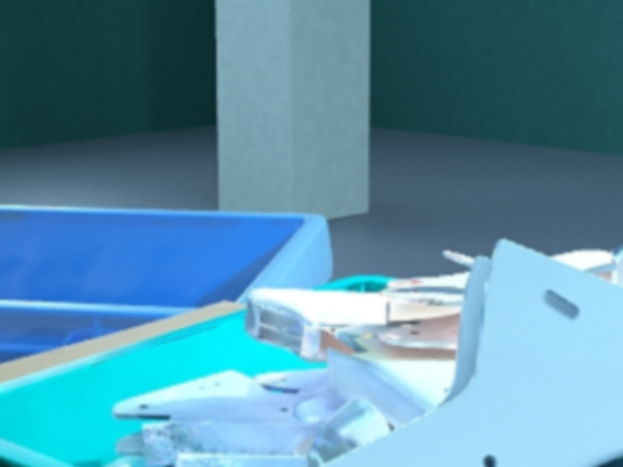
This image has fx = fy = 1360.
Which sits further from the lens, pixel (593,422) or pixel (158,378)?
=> pixel (158,378)
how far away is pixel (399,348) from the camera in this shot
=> approx. 56.0 centimeters
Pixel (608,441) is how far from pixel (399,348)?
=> approx. 19.1 centimeters
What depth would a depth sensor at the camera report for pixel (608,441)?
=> approx. 37.4 centimeters
